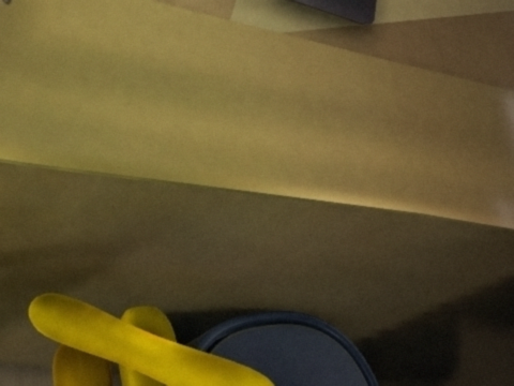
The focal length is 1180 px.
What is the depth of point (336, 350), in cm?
66.3
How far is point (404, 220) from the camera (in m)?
0.560
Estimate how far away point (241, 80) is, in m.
0.441
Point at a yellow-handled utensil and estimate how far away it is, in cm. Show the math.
Location: (180, 361)
Edge pixels: (141, 372), (155, 335)
Size in pixels = √((155 − 141)² + (372 − 335)²) = 40 px
Actual size ≈ 1.7 cm
Depth = focal length × actual size / size in pixels = 1180 × 1.7 / 40 = 50.1 cm
